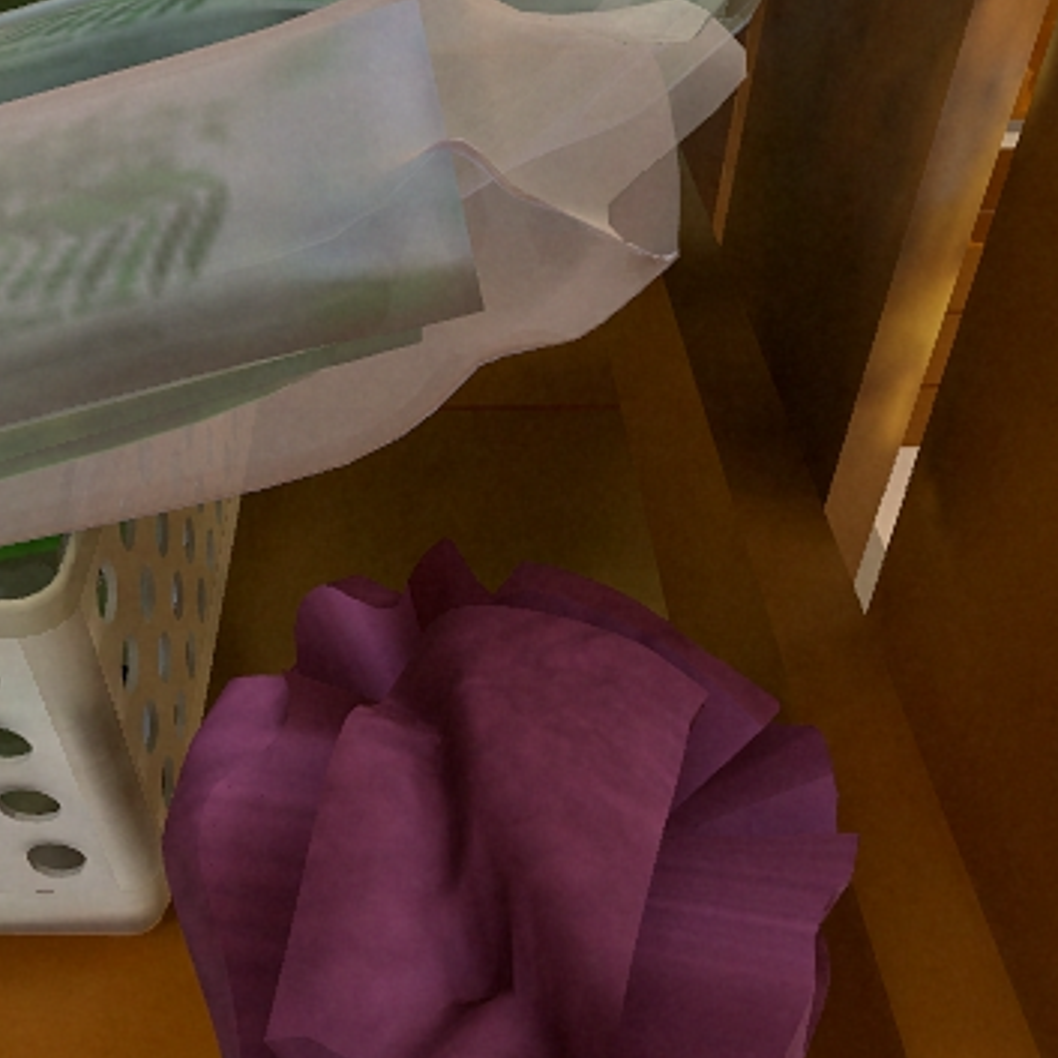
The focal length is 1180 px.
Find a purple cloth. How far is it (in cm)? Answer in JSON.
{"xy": [606, 810], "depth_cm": 12.1}
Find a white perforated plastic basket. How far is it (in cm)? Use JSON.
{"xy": [73, 738], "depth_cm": 17.9}
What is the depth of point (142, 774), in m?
0.20
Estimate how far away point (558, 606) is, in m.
0.15
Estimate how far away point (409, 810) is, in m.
0.13
